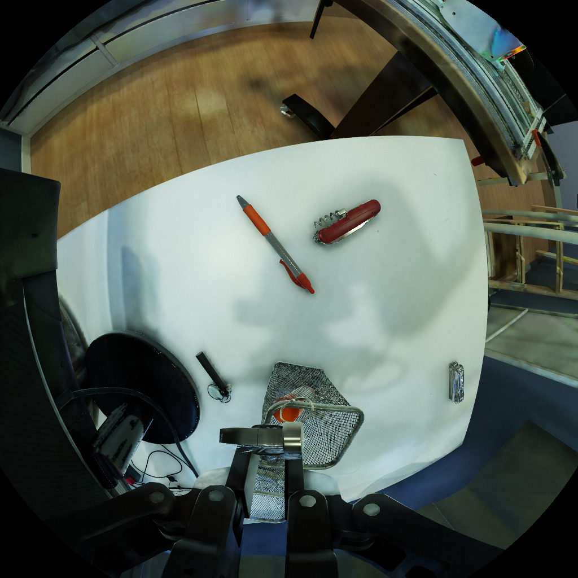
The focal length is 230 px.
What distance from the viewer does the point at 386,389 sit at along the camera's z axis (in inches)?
13.06

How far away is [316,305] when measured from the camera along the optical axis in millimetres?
287

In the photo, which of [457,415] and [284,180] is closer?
[284,180]

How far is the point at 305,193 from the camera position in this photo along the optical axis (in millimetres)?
259

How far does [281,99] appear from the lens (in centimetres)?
85.2

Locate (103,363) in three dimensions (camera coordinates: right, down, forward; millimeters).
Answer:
(-264, 106, 246)

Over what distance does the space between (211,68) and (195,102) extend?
0.239m

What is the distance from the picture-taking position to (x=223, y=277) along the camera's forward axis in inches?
10.48

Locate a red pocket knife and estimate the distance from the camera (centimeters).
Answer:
[358,217], 25.5 centimeters

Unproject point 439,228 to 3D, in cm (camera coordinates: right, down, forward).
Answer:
(22.4, -9.0, 29.1)

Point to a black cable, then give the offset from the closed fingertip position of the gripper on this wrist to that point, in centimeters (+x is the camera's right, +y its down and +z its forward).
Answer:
(153,403), offset (-17.1, 7.6, 15.2)

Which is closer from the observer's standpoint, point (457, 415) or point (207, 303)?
point (207, 303)

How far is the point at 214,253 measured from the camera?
259 millimetres

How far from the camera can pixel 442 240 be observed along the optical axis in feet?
0.967

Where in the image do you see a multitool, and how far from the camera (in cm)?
[456, 371], 32.0 cm

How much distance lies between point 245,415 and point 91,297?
11.11 inches

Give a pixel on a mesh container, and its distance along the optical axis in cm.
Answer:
(272,393), 22.9 cm

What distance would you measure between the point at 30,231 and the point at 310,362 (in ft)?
1.110

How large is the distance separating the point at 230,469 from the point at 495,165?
1.925ft

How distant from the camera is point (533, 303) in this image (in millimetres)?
827

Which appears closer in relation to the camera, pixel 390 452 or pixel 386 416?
pixel 386 416
